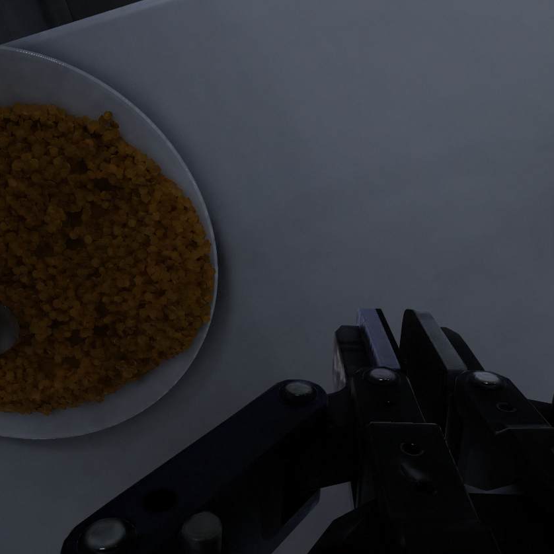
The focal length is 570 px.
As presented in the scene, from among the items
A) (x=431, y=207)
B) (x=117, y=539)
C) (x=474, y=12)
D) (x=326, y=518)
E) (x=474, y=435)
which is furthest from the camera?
(x=326, y=518)

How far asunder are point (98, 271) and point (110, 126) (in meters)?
0.068

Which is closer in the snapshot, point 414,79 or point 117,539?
point 117,539

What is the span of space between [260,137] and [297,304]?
0.085 metres

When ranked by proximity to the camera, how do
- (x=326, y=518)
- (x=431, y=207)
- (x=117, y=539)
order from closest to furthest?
(x=117, y=539)
(x=431, y=207)
(x=326, y=518)

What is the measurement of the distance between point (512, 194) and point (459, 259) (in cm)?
3.9

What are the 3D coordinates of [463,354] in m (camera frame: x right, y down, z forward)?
(0.047, 0.019, 0.145)

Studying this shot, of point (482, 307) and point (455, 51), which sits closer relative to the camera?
point (455, 51)

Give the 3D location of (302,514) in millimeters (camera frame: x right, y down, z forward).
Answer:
(5, 48, 116)

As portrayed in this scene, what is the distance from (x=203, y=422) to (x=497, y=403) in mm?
224

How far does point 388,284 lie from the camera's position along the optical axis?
0.284m

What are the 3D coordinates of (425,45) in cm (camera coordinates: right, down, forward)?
(6.4, -9.9, 24.4)

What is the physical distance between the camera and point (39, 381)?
288mm

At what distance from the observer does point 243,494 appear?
0.094 meters

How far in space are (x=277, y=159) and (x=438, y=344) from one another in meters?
0.145

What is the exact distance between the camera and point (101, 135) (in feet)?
0.815

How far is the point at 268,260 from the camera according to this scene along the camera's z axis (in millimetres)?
279

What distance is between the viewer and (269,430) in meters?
0.104

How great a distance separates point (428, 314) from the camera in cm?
15.8

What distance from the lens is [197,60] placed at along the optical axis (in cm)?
24.5

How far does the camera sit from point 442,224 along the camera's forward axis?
273mm

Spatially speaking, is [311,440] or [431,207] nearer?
[311,440]

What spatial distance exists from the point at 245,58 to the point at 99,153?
0.249 feet
